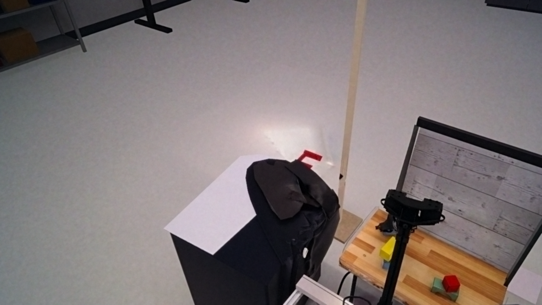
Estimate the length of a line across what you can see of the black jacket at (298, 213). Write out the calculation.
Actual span ≈ 44.0 cm
Endpoints: (283, 159), (315, 274)
Span in pixels = √((315 − 283)² + (274 − 159)²) = 119 px
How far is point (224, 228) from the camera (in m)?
1.21
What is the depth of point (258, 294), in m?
1.09
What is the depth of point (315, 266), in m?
1.33
